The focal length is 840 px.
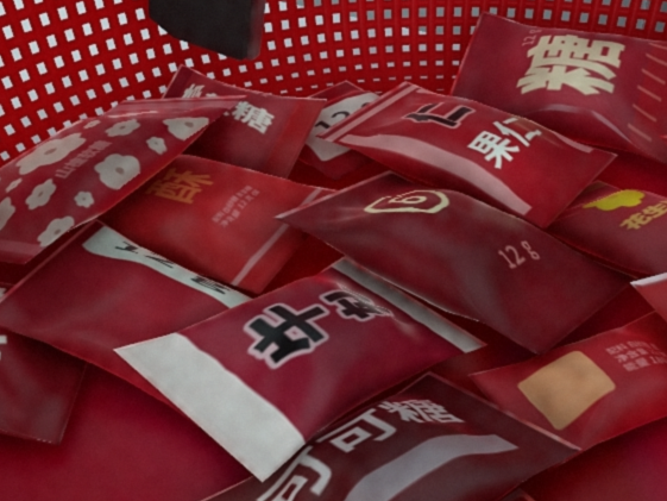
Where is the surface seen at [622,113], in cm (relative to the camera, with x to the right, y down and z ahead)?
(7.1, -3.4, 21.1)

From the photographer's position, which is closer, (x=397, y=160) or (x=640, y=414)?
(x=640, y=414)

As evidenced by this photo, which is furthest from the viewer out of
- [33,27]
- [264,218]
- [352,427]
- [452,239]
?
[33,27]

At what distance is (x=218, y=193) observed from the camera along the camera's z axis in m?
0.182

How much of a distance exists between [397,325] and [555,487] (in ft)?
0.124

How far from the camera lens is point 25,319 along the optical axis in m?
0.151

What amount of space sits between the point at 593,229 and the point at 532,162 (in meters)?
0.027

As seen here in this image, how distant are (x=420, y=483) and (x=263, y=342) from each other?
0.118 feet

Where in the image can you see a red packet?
[106,169]

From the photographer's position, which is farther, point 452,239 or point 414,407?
point 452,239

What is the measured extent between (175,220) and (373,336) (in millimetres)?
56

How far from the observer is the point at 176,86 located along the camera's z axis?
224 millimetres

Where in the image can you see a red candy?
(520,164)

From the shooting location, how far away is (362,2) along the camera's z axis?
0.248 meters

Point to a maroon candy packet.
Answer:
(523, 287)

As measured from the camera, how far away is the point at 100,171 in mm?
170

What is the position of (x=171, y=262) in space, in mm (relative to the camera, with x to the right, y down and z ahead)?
(-32, 2, 167)

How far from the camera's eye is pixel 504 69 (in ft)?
0.749

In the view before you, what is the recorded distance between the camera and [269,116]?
0.208 meters

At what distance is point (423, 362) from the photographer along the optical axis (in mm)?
149
